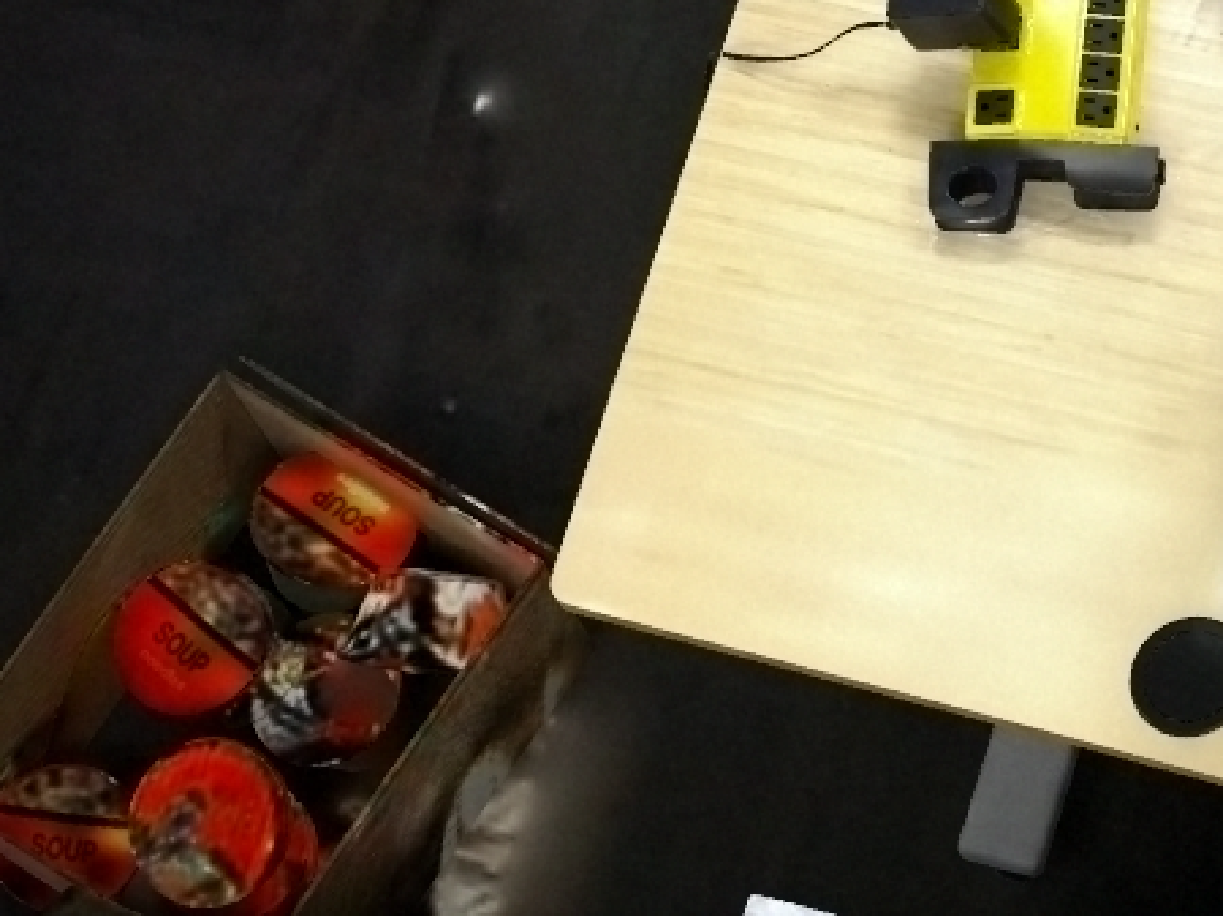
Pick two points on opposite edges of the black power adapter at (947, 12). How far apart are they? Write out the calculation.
Real size ≈ 9.7 cm
Edge pixels: (885, 12), (1021, 12)
Size in the image = 1021 - 885 = 136 px
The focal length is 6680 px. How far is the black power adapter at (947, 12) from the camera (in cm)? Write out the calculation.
Distance from the camera = focal length × real size / size in the image = 6680 × 9.7 / 136 = 476.4 cm
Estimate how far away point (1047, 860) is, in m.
5.432
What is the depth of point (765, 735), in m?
5.500
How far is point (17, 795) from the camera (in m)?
5.461
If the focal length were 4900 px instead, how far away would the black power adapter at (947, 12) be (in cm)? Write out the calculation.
Distance from the camera = focal length × real size / size in the image = 4900 × 9.7 / 136 = 349.5 cm
